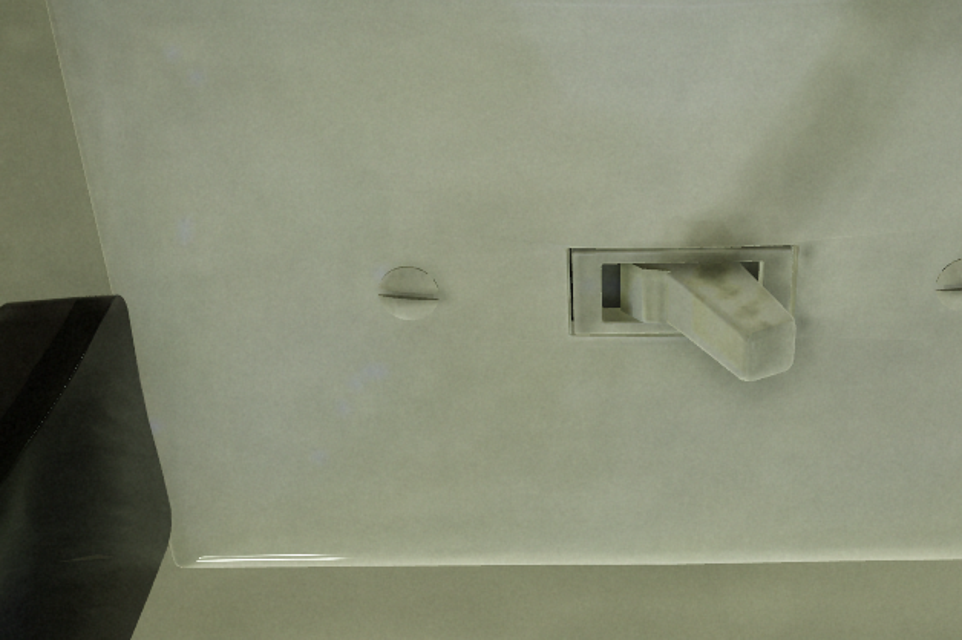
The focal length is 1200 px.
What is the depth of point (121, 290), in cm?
13.0
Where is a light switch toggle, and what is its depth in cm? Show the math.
Pixel: (739, 305)
Opposite edges: (639, 263), (794, 351)
Apparent size = sqrt((794 - 639)^2 + (351 - 263)^2) = 178 px
Actual size ≈ 1.9 cm
Depth = focal length * actual size / apparent size = 1200 * 1.9 / 178 = 12.8 cm
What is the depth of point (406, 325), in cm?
13.2
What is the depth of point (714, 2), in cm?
11.4
